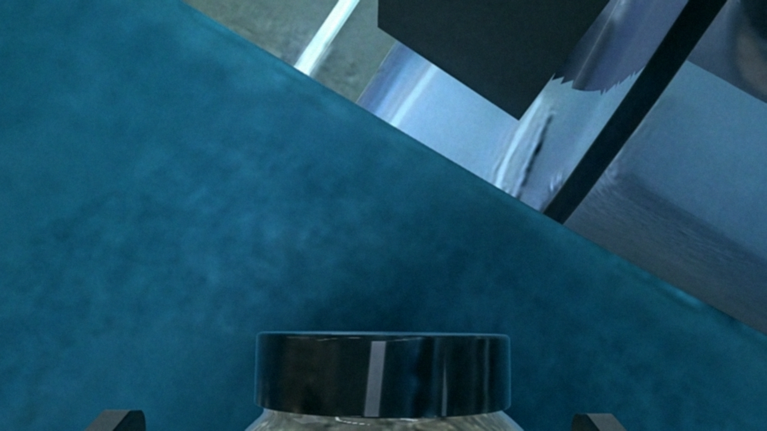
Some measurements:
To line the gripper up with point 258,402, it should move 24 mm left and 1 mm up.
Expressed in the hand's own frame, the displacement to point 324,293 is 11 mm left, 16 mm up and 70 mm forward.
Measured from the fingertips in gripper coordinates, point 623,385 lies 79 mm right, 11 mm down and 62 mm forward.
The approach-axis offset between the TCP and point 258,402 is 20 mm.
